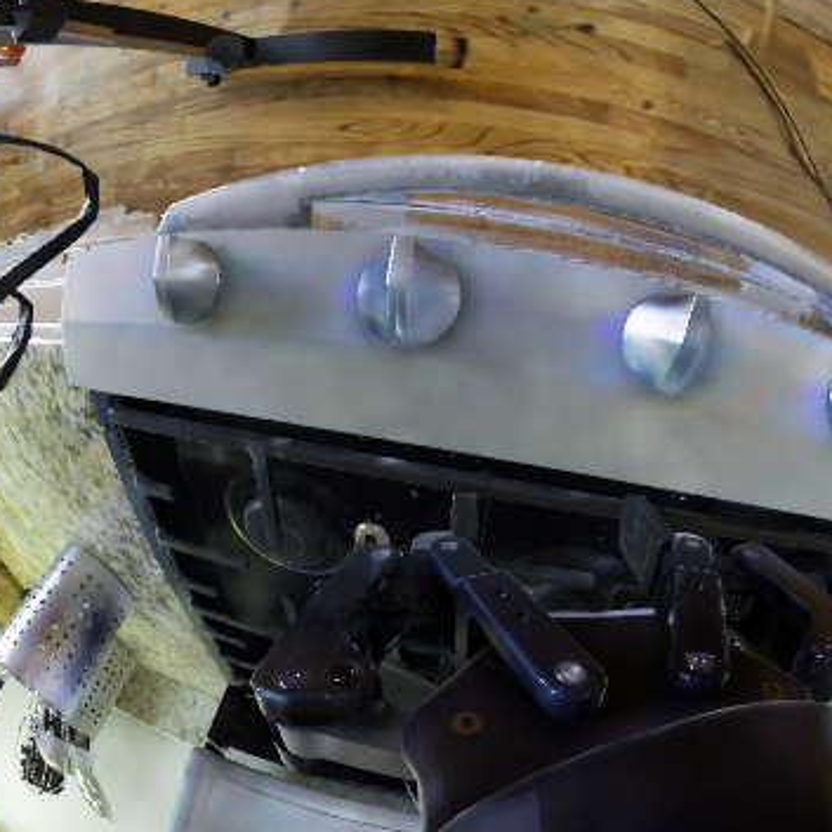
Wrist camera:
Where along the depth axis is the stove knob seen at <675, 361>, counting from the camera? Give it in inches.
Answer: 6.9
If we only count the gripper's forward direction, how far is the stove grate seen at <573, 500> from the fingertips? Give it in inches.
Answer: 2.1
how much left or right till im lined up with the stove grate seen at <573, 500>
Give it in inches. Count right as positive.
Answer: 0.9
Lateral offset, tool tip to the stove knob seen at <675, 361>? Give it in inches. Positive means right.
Answer: 2.2
